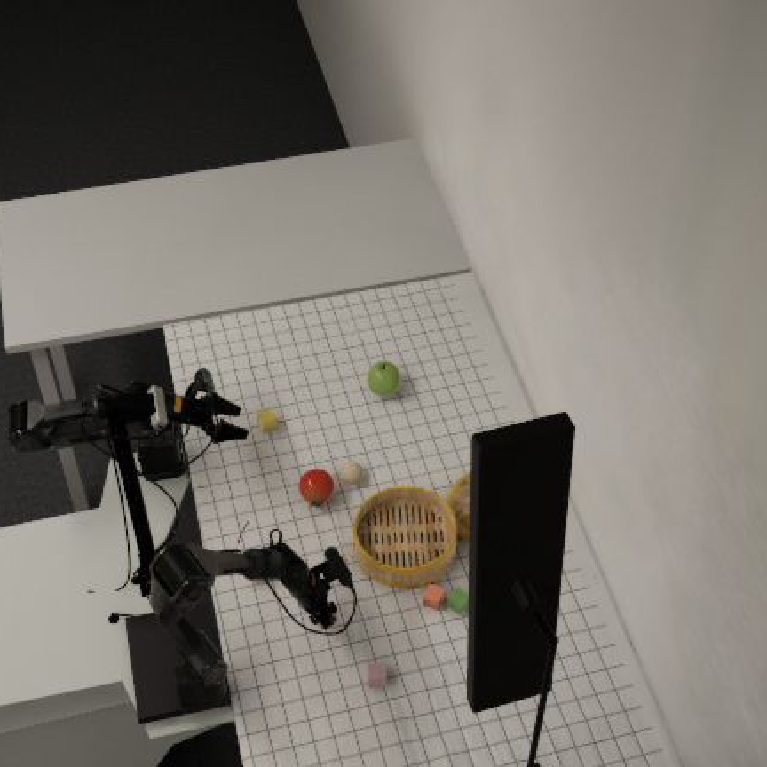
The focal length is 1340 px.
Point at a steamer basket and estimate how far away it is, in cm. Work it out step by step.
Location: (380, 572)
Opposite edges: (353, 537), (455, 537)
Apparent size = 455 - 353 = 102 px
True size: about 21.7 cm
Depth = focal length * true size / apparent size = 1340 * 21.7 / 102 = 285.1 cm
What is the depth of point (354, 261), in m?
3.474
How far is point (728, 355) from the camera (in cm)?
197.6
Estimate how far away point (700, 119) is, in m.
1.928
